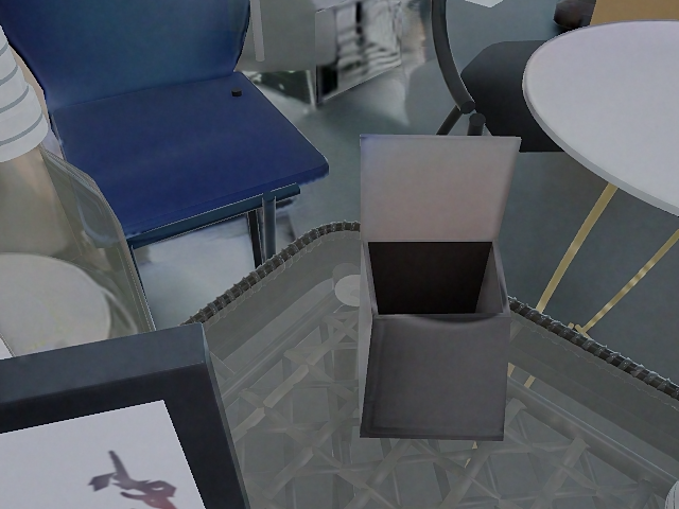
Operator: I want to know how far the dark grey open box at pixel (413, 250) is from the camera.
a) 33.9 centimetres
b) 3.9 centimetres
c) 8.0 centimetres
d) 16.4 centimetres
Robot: a)
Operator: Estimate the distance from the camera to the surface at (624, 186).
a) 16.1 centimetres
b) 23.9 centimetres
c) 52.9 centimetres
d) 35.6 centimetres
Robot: c)
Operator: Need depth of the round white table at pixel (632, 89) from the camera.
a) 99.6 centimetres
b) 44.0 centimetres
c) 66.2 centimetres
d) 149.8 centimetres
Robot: c)
